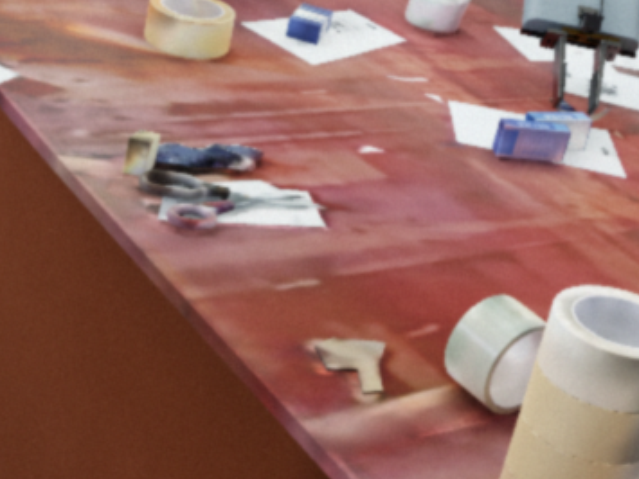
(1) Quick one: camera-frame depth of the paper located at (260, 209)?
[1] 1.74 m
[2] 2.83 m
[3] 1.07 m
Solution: [1] 1.74 m
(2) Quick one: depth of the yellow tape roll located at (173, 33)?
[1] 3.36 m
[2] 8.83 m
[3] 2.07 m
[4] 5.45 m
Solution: [3] 2.07 m
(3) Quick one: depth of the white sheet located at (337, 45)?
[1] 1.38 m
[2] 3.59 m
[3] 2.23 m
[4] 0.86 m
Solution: [3] 2.23 m
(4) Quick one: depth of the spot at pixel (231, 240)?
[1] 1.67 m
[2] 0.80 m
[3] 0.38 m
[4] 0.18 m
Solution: [1] 1.67 m
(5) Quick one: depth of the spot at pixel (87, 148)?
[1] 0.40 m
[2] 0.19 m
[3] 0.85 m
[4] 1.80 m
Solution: [4] 1.80 m
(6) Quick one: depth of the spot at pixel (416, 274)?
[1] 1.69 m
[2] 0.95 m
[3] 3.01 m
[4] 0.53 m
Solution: [1] 1.69 m
